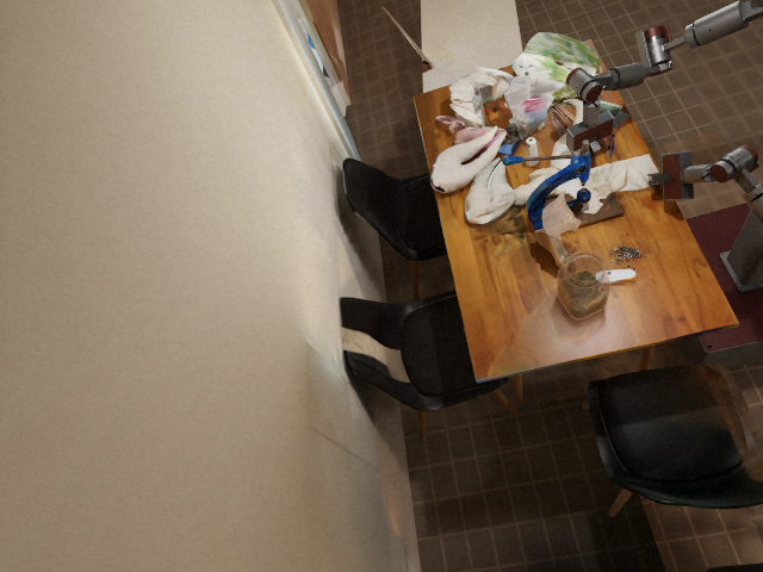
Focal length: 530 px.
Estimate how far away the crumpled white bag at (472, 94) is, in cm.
218.7
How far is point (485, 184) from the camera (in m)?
1.98
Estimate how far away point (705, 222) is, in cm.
220.5
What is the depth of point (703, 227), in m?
2.20
